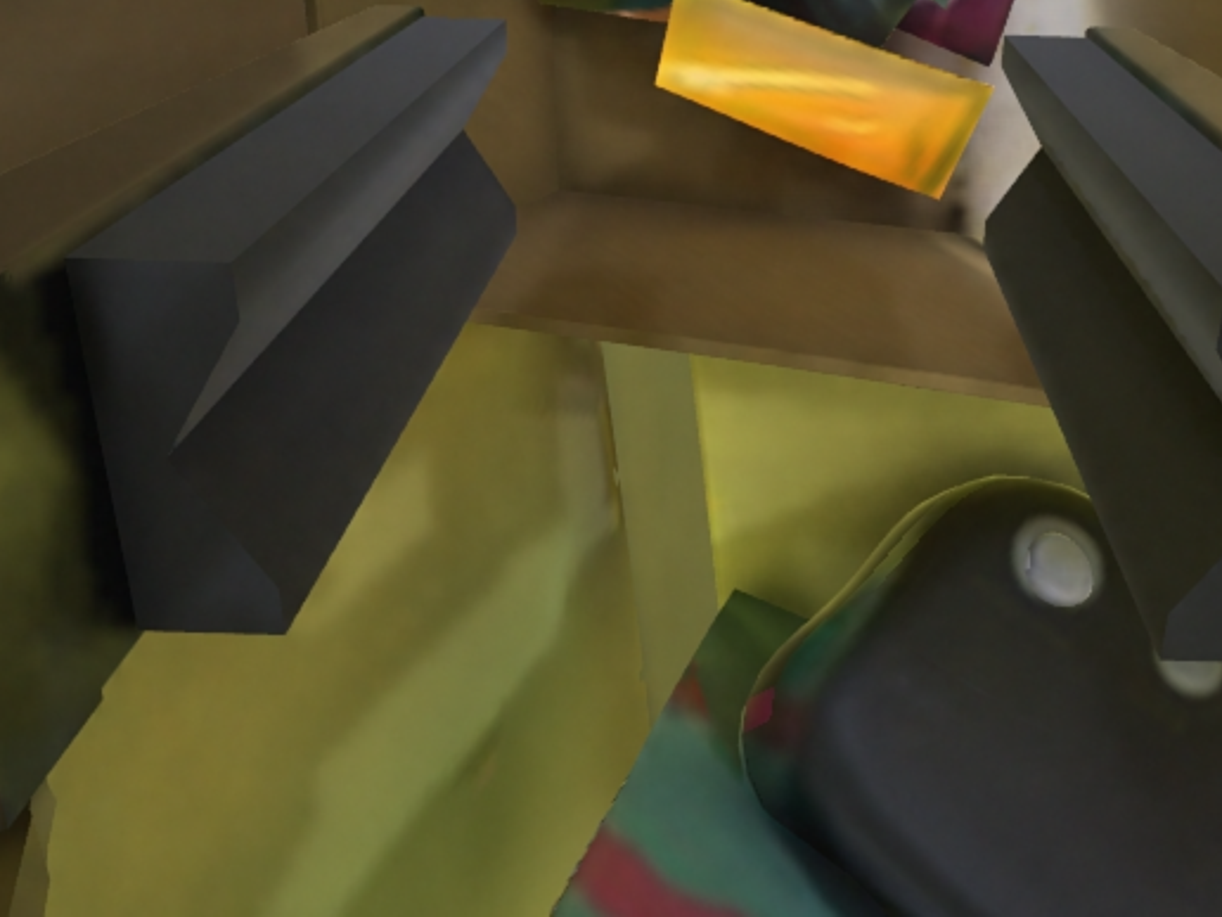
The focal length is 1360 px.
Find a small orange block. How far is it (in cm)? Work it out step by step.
Pixel: (711, 43)
Edges: (666, 38), (965, 142)
Apparent size = sqrt((965 - 666)^2 + (142 - 38)^2) = 317 px
Physical size ≈ 3.8 cm
Distance = focal length * physical size / apparent size = 1360 * 3.8 / 317 = 16.3 cm
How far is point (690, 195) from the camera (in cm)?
18.8
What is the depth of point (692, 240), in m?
0.175
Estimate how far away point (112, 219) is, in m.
0.065
